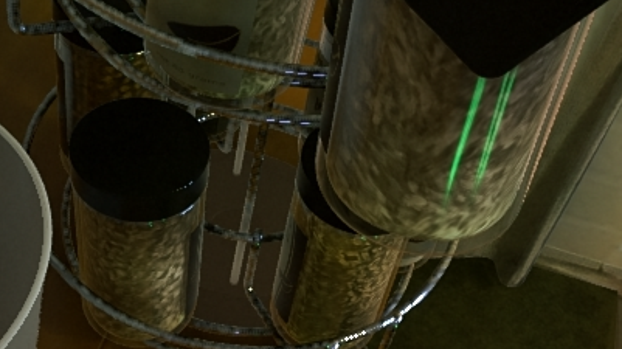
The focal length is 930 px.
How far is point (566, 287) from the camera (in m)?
1.581
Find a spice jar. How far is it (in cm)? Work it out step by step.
Pixel: (114, 266)
Opposite edges: (79, 258), (201, 258)
Apparent size = 201 - 79 = 122 px
Physical size ~ 4.1 cm
Distance from the camera = focal length * physical size / apparent size = 930 * 4.1 / 122 = 31.3 cm
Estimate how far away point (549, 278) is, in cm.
158.8
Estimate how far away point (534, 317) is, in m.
1.526
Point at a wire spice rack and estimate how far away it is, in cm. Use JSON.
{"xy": [262, 197], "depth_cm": 42.0}
